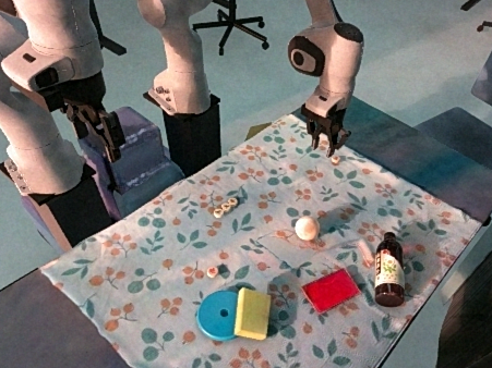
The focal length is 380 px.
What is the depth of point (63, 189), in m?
1.001
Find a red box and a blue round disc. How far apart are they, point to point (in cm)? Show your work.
Red box: pixel (331, 284), depth ~ 88.6 cm
Blue round disc: pixel (218, 305), depth ~ 82.9 cm
Difference across the image ~ 25.8 cm
Depth difference = 88.6 - 82.9 = 5.7 cm
Straight-line distance = sqrt(difference across the image**2 + depth difference**2) = sqrt(25.8**2 + 5.7**2) = 26.4 cm
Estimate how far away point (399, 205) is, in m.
1.081
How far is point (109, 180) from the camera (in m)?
1.185
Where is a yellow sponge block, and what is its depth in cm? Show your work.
Pixel: (255, 321)
Opposite edges: (249, 338), (255, 290)
Size in the image = sqrt((255 - 249)**2 + (338 - 290)**2) = 48 px
Physical size ~ 10.1 cm
Depth = focal length * physical size / size in the image = 380 * 10.1 / 48 = 80.0 cm
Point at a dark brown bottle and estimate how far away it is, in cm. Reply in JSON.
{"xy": [392, 260], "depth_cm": 87.9}
